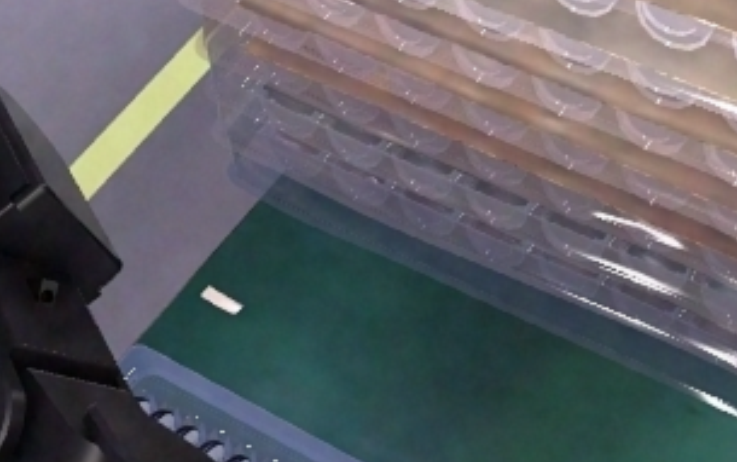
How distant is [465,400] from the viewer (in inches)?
43.87

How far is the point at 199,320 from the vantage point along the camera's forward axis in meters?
1.17

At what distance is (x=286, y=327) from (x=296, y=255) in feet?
0.19

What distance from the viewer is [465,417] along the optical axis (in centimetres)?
110.7

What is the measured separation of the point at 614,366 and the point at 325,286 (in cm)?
20.2

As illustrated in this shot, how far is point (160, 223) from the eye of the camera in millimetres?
2184

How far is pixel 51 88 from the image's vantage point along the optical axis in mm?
2341

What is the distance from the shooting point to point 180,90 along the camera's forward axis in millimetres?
2316

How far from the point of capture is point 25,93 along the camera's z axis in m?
2.34

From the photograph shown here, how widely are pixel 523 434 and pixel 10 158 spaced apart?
359 mm

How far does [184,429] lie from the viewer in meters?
1.07

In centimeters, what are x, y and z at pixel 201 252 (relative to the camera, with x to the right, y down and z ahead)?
(-20.5, 2.7, 215.1)

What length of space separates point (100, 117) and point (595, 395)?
4.323ft

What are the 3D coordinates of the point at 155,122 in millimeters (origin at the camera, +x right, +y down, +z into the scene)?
(-278, -142, 2286)

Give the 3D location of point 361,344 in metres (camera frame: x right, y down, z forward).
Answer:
(-0.005, 0.074, 1.147)

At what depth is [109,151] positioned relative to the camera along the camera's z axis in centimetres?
226.3
